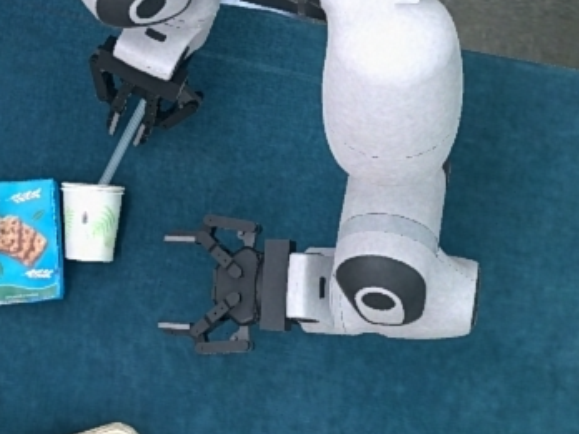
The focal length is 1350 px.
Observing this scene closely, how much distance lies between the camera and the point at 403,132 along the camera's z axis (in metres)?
1.021

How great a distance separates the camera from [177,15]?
1.298 metres

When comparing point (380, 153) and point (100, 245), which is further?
point (100, 245)

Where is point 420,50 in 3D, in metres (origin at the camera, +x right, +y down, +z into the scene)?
(0.094, -0.120, 0.974)

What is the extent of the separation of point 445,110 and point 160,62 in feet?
1.314

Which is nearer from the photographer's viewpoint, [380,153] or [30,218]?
[380,153]

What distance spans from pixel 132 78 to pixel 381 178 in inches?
15.05

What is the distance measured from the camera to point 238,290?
1415 millimetres

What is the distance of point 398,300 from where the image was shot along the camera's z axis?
1.269 metres

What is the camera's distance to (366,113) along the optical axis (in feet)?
3.314

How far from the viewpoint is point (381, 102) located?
995 millimetres

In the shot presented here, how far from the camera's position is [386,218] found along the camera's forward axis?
49.90 inches

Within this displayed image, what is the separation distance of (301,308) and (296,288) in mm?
20

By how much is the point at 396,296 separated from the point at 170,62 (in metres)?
0.323

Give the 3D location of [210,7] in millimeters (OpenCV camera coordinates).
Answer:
(-80, -212, 1352)

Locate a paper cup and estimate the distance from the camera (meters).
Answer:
(85, 240), 1.488 meters

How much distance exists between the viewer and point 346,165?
1087 mm

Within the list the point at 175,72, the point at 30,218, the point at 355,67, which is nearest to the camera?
the point at 355,67
